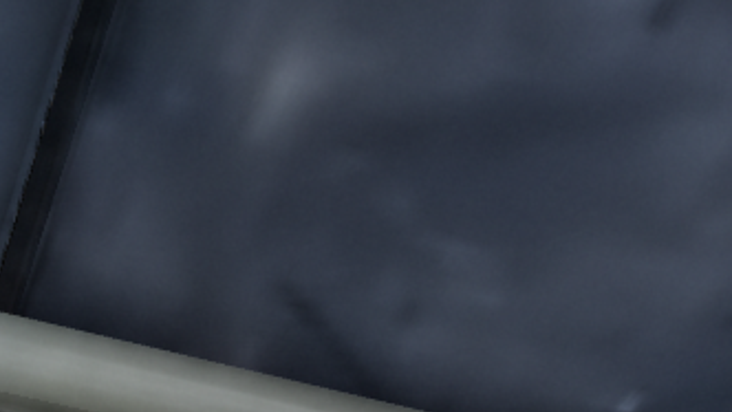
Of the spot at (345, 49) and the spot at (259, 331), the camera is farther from the spot at (259, 331).
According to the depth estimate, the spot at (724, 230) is sixteen centimetres from the camera.
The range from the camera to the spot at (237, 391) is sixteen centimetres.
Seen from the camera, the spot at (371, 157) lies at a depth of fifteen centimetres.
